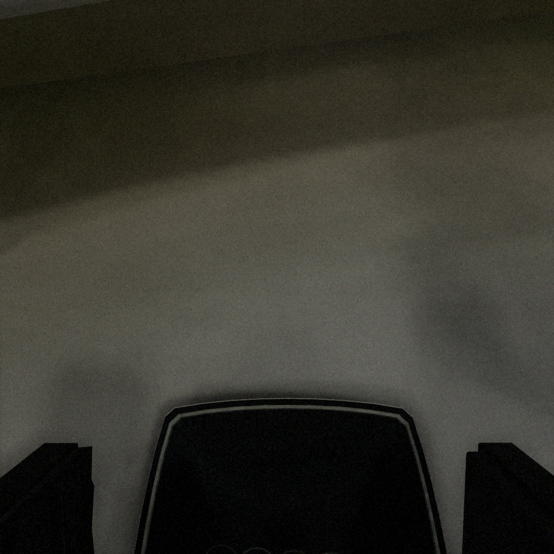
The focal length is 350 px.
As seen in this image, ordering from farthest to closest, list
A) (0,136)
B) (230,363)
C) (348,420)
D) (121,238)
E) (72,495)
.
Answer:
(0,136) > (121,238) > (230,363) > (348,420) > (72,495)

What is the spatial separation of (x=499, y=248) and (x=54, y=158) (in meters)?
0.199

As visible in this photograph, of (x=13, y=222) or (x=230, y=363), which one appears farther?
(x=13, y=222)

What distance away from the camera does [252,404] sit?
94mm

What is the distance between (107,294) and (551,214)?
18.2 centimetres

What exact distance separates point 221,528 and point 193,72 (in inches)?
8.27

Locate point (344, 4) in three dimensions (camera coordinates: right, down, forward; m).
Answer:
(0.037, -0.151, 0.194)

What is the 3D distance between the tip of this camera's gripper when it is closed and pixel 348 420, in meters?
0.031

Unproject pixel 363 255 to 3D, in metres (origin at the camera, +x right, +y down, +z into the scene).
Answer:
(0.034, -0.009, 0.138)

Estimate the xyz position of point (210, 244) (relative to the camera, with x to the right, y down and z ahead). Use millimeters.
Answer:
(-27, -13, 141)

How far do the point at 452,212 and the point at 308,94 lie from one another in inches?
3.86

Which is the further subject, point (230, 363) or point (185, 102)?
point (185, 102)

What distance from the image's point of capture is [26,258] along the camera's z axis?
13.9 centimetres

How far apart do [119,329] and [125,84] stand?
144 millimetres

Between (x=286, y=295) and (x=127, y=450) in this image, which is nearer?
(x=127, y=450)

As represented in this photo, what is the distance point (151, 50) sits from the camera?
0.192m

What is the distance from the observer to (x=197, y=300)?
0.129 metres

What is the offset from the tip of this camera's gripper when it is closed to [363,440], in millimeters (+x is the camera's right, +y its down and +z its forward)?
(21, -5, 20)

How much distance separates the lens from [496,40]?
209mm

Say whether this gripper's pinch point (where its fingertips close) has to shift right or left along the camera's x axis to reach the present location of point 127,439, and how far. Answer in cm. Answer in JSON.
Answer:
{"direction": "left", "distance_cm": 4.6}

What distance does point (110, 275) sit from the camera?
13.5 cm

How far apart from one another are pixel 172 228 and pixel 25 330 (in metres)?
0.064

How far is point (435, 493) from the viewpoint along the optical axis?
0.100 m

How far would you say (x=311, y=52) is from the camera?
205 millimetres

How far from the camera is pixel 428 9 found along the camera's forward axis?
0.206m

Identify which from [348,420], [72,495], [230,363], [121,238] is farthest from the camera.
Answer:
[121,238]

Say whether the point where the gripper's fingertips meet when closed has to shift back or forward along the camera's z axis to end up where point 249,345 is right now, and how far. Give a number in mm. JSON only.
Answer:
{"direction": "forward", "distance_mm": 53}
